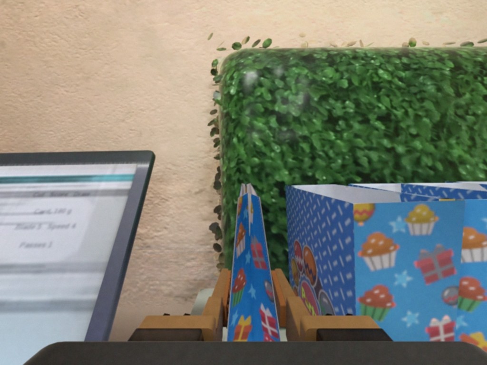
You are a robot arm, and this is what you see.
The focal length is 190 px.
Pointing the fingers straight at the spot at (399,66) calls for a shift of 0.196 m to the right and 0.210 m up.
Seen from the wrist camera, the spot at (270,203) is offset from the fingertips by 0.029 m to the right.
Expressed in the hand's own frame, the displacement to the spot at (325,127) is 0.096 m to the right, 0.129 m up and 0.112 m forward.
The distance between the lens and the spot at (399,66) is 0.247 m.
Looking down the gripper's axis, the fingertips are behind the spot at (270,203) by 0.110 m.
